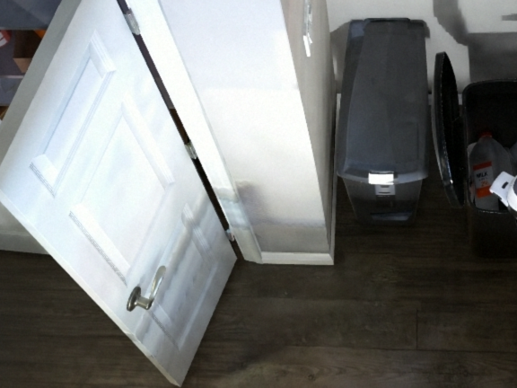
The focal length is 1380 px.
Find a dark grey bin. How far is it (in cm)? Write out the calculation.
Position in the image: (387, 84)
Endpoints: (338, 121), (428, 121)
Span in the image = 428 - 338 = 90 px
True span ≈ 25.2 cm
Depth = focal length × true span / span in the image = 1380 × 25.2 / 90 = 386.4 cm
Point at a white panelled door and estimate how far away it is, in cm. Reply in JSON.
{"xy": [97, 152], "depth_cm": 285.9}
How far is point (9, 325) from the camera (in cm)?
448.8
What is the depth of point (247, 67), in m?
2.971
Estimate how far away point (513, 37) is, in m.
4.021
